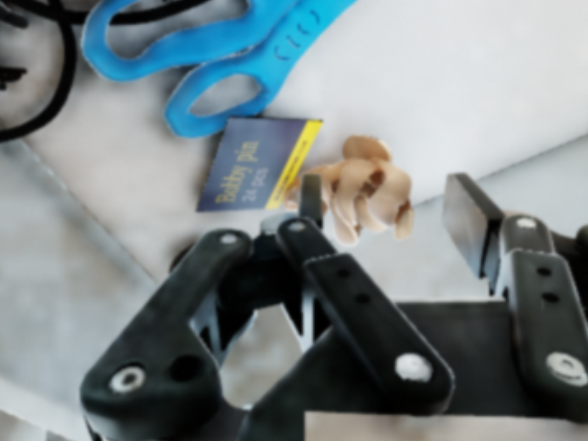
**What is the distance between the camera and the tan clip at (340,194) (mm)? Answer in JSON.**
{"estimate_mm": 174}

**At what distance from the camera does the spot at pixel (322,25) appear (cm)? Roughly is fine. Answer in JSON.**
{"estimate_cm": 15}

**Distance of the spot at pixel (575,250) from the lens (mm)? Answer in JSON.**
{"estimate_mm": 121}

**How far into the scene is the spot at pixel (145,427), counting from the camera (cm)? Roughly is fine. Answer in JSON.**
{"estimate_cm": 8}

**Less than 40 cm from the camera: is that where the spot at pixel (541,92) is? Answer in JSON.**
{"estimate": true}

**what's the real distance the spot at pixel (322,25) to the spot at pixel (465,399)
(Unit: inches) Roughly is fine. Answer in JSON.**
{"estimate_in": 5}

